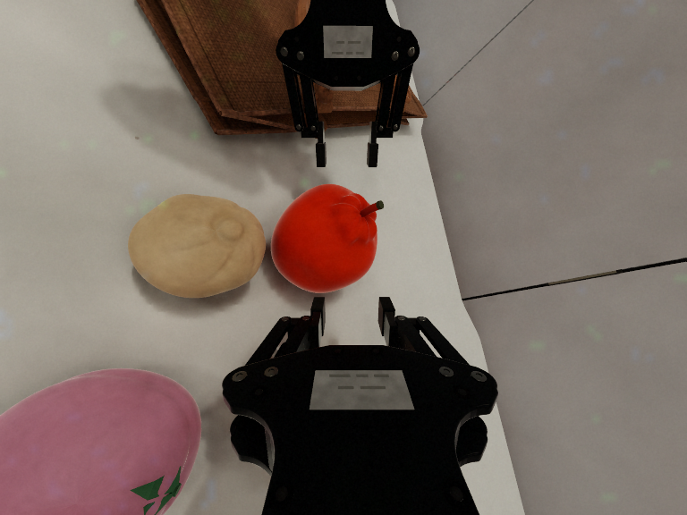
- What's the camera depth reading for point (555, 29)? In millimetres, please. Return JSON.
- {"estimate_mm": 310}
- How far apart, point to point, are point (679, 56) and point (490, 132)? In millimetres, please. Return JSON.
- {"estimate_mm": 167}
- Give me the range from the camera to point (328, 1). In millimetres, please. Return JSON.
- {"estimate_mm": 135}
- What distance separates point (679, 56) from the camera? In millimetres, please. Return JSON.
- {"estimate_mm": 225}
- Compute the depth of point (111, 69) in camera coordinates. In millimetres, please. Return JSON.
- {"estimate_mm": 160}
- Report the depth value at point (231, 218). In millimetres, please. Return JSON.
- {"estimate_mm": 126}
